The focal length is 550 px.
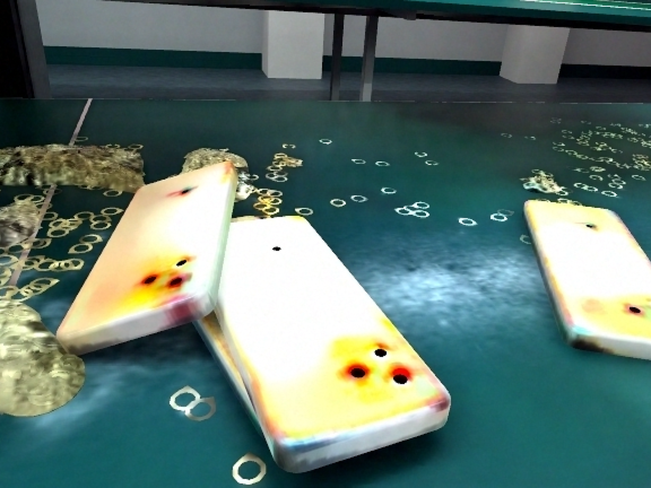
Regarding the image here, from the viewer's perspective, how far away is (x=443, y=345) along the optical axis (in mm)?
193

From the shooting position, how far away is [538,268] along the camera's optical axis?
0.24m

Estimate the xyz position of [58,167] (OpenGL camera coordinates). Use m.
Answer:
(-0.140, 0.040, -0.301)

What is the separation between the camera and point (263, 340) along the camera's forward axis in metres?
0.17

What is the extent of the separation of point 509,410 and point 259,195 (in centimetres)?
17.7

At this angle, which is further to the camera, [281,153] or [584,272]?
[281,153]

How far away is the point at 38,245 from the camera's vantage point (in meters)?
0.24

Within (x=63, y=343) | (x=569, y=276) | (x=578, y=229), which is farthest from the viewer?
(x=578, y=229)

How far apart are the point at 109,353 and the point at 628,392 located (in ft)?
0.55

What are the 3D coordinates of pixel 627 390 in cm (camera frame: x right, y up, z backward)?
(9.9, -4.8, -17.6)

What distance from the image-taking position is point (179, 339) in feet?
0.62

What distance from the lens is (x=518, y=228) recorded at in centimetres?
28.0

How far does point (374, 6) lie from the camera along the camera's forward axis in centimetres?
161.0

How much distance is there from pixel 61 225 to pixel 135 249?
6.1 centimetres

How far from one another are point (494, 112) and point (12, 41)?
0.40 meters

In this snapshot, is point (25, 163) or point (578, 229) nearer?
point (578, 229)

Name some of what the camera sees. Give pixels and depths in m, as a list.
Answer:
- cream phone back cover (187,232): 0.214 m

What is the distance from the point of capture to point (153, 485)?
5.47 inches
